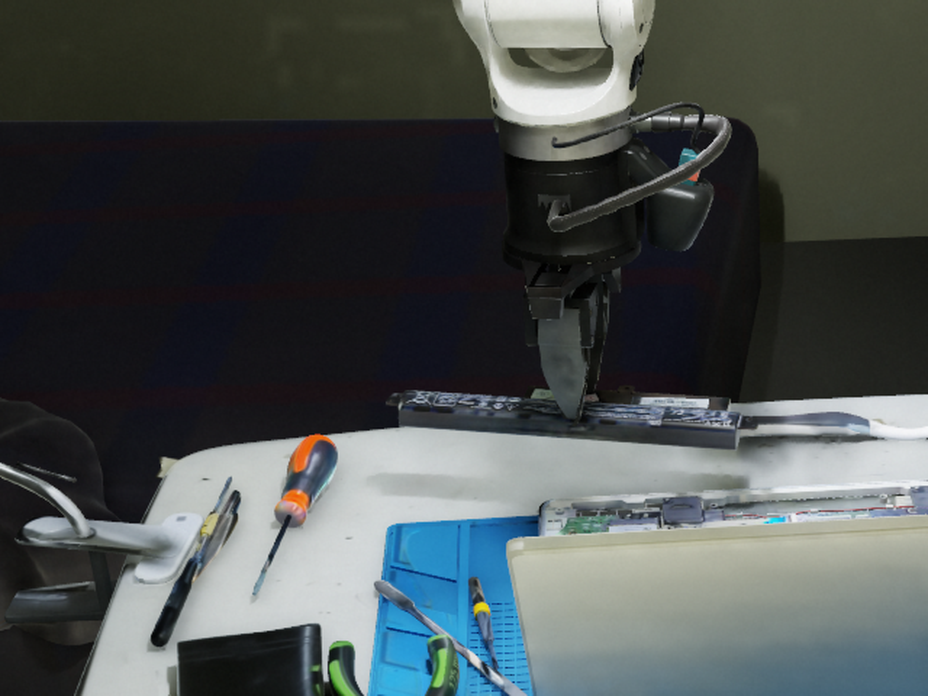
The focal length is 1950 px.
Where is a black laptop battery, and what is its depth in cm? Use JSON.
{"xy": [431, 408], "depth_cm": 117.8}
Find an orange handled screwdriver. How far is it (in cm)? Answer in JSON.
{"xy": [305, 482], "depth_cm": 121.1}
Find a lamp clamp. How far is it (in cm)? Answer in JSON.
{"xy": [158, 561], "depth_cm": 117.0}
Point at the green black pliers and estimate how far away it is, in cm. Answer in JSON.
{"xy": [438, 686], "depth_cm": 101.4}
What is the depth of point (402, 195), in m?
2.28
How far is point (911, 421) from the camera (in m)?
1.25
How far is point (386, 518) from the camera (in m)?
1.20
